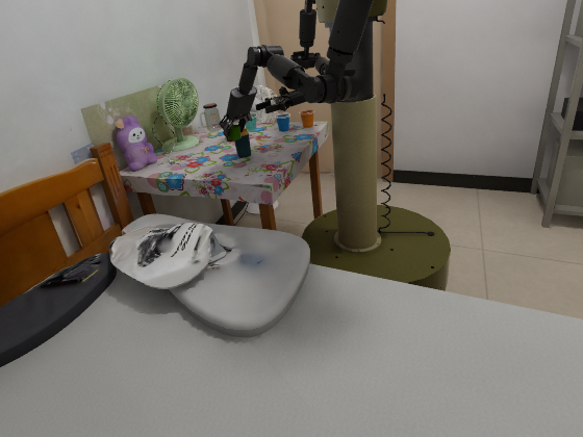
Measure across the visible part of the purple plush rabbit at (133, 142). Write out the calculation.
Actual span ≈ 22.0 cm
Endpoints: (122, 118), (144, 166)
Span in the image = √((144 − 122)² + (166 − 118)²) = 53 px
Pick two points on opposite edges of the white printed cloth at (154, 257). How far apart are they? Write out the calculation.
Actual span ≈ 31.6 cm
Endpoints: (111, 262), (211, 252)
Span in the image = √((211 − 111)² + (262 − 252)²) = 100 px
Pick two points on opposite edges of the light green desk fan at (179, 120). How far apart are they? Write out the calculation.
Actual span ≈ 32.9 cm
Endpoints: (174, 79), (184, 149)
Span in the image = √((184 − 174)² + (149 − 79)²) = 71 px
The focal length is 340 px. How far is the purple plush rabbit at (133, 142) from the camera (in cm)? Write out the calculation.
Depth = focal length × actual span / span in the image = 340 × 22.0 / 53 = 141.1 cm
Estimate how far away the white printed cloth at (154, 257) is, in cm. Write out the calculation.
Depth = focal length × actual span / span in the image = 340 × 31.6 / 100 = 107.4 cm
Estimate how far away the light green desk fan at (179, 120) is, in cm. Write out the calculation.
Depth = focal length × actual span / span in the image = 340 × 32.9 / 71 = 157.5 cm
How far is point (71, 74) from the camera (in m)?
1.266
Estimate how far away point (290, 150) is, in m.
1.434
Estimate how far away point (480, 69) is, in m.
2.069
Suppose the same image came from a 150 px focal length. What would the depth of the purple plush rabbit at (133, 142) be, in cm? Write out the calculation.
Depth = focal length × actual span / span in the image = 150 × 22.0 / 53 = 62.3 cm
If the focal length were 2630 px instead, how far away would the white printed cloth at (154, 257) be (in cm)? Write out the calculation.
Depth = focal length × actual span / span in the image = 2630 × 31.6 / 100 = 831.1 cm
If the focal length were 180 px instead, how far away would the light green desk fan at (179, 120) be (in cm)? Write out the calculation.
Depth = focal length × actual span / span in the image = 180 × 32.9 / 71 = 83.4 cm
